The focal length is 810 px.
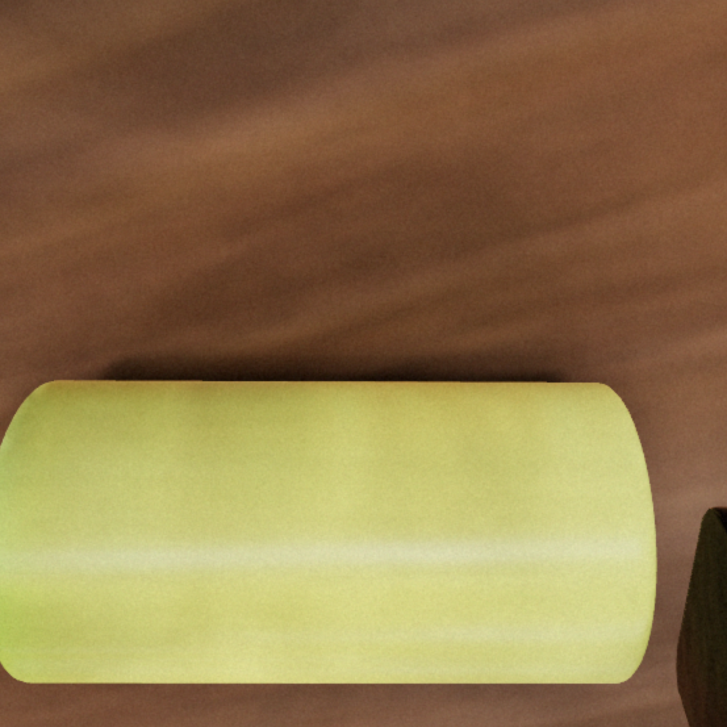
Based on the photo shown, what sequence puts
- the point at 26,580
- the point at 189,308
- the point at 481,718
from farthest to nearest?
1. the point at 481,718
2. the point at 189,308
3. the point at 26,580

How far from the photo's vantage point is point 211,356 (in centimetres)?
9.3

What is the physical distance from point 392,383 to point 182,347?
26 millimetres

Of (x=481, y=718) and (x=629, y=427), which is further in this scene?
(x=481, y=718)

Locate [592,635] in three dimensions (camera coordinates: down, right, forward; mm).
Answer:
(24, 20, 71)

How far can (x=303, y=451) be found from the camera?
73 mm

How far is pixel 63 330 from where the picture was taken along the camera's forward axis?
0.09m

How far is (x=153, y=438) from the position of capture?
0.241ft

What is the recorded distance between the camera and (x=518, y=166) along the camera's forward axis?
83mm

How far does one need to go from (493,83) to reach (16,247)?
0.05m

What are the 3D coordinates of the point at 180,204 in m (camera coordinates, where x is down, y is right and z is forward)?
(-0.017, -0.019, 0.085)

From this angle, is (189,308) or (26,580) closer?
(26,580)

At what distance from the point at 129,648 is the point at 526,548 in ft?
0.12

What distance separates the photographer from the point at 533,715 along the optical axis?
11.9cm

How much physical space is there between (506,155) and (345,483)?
37 millimetres

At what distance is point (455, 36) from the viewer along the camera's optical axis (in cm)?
7.7

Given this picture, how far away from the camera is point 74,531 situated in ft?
0.23
